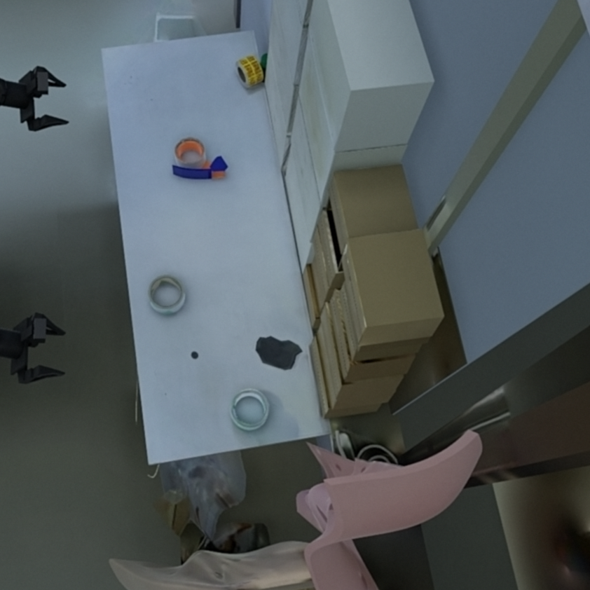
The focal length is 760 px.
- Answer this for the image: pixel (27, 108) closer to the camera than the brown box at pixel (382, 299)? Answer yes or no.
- no
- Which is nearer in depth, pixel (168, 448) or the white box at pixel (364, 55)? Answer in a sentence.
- Of the white box at pixel (364, 55) and pixel (168, 448), the one nearer the lens is the white box at pixel (364, 55).
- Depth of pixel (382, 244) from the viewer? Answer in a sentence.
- The z-distance from the camera to pixel (382, 244) is 1.3m.
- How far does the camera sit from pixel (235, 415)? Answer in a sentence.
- The range from the camera to pixel (235, 415) is 1.8m.
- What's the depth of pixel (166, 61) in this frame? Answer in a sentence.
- In camera coordinates, pixel (166, 61) has a depth of 2.2m.
